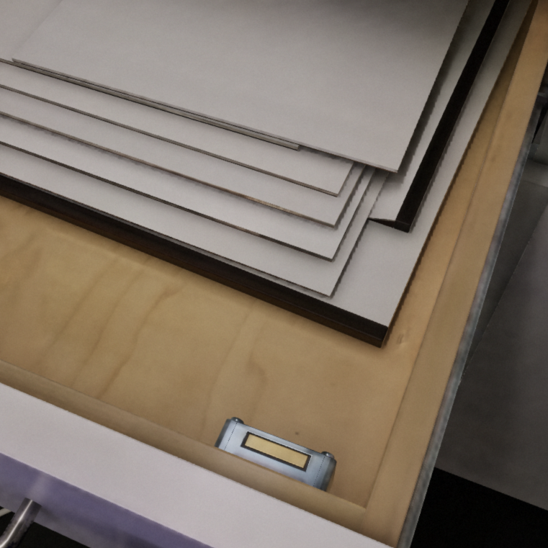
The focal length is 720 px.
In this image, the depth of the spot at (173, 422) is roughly 12.6 inches.
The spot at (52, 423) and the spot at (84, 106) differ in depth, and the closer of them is the spot at (52, 423).
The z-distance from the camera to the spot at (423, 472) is 10.5 inches.
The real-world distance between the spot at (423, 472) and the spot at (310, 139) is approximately 7.1 inches.
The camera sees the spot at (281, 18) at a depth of 16.6 inches.
